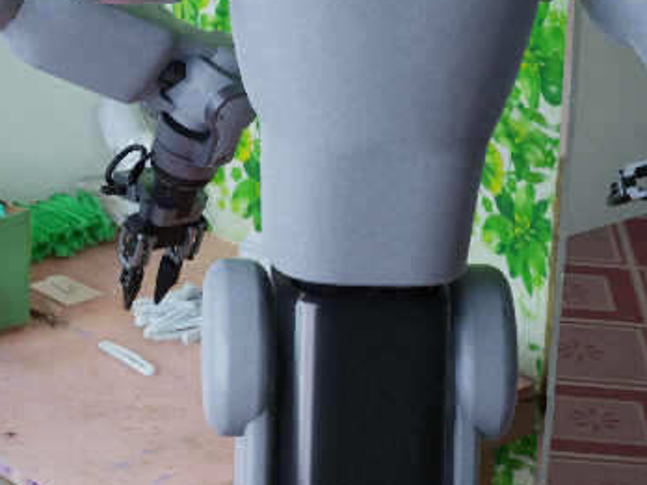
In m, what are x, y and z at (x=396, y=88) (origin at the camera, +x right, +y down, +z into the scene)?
(0.061, -0.128, 2.262)

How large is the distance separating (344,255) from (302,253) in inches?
1.45

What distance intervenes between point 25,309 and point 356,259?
795 mm

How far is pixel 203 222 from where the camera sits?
289.2 centimetres

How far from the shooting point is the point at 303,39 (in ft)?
7.378

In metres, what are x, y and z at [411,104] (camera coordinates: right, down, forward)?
(0.073, -0.114, 2.271)

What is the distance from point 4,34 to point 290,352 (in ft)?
1.578

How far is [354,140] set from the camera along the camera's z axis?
2281 mm

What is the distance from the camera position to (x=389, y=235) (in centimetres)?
232.6

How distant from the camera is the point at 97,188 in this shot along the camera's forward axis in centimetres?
335.4

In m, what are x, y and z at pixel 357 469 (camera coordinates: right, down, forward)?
(0.030, 0.196, 2.371)

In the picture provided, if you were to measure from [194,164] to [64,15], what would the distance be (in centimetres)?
24.6

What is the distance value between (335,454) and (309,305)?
0.131m

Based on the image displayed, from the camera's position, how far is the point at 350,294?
7.784ft

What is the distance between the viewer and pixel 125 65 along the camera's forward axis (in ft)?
8.807

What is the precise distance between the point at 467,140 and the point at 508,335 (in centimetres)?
20.1

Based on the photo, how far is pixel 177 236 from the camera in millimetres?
2886

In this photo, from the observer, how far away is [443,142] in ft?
7.526
